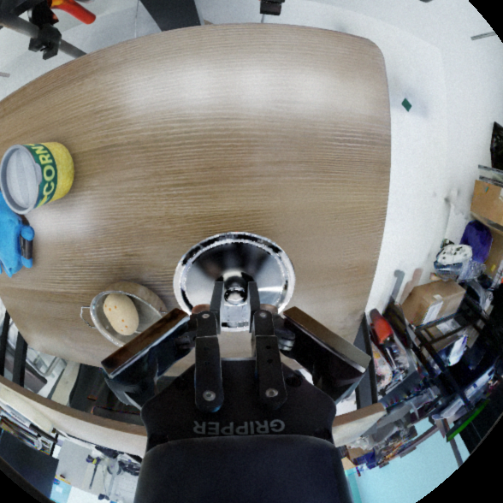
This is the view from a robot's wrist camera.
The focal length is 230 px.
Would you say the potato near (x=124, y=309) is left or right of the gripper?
Should be left.
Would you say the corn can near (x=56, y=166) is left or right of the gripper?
Should be left.
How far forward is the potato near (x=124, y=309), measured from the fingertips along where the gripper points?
34 millimeters.
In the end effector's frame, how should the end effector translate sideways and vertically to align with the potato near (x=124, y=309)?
Move the gripper 122 millimeters left and 57 millimeters down.
